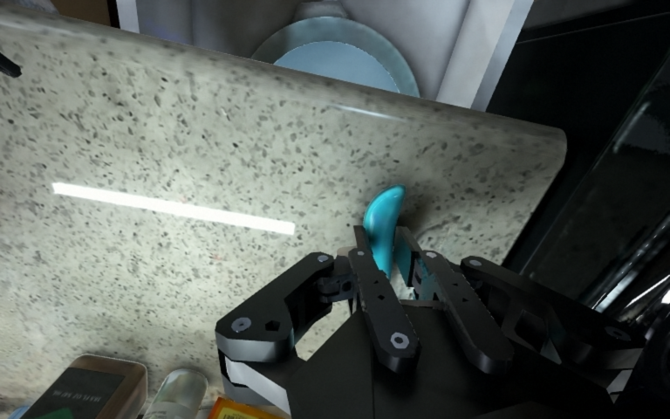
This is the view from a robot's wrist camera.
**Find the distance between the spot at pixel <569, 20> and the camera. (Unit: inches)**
The spot at pixel <569, 20> sits about 7.0 in away.

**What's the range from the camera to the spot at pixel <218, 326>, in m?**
Looks like 0.077 m.

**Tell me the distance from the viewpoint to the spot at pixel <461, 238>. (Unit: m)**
About 0.178 m.

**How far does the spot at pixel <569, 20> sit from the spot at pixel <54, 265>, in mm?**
It comes to 409 mm.

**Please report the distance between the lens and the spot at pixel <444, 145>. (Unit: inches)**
5.9 in.

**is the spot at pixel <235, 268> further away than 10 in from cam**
no

